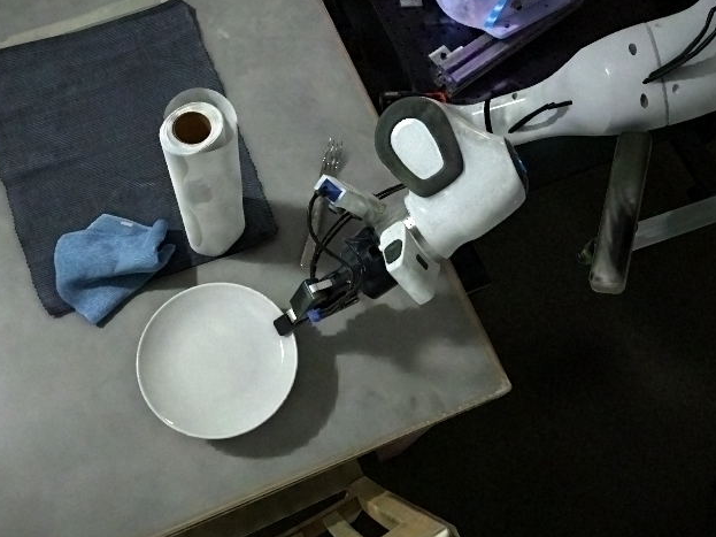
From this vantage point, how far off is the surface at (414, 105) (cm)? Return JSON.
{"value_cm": 84.2}

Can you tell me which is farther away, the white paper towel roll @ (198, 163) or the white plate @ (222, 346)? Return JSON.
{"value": "white plate"}

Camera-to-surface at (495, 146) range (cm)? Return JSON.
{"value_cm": 83.7}

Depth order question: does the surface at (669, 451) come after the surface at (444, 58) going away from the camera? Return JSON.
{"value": true}

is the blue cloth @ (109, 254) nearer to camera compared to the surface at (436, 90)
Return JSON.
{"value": true}

